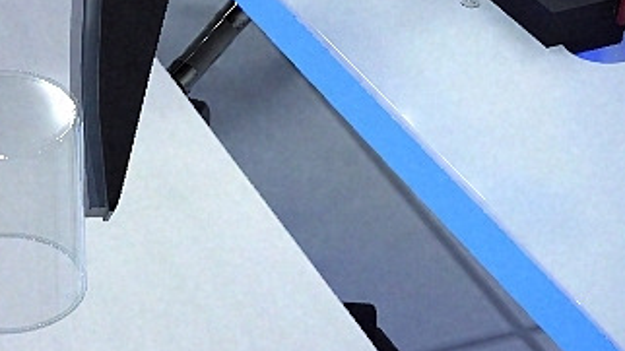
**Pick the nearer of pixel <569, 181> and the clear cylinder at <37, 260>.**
The clear cylinder at <37, 260>

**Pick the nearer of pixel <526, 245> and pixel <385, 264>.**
Pixel <526, 245>

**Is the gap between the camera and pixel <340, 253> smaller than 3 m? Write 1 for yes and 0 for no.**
1

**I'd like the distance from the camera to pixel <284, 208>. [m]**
Around 1.8 m

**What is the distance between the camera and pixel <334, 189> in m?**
Around 1.9 m

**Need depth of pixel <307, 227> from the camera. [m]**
Around 1.8 m

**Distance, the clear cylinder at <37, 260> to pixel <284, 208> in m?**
Around 1.6 m

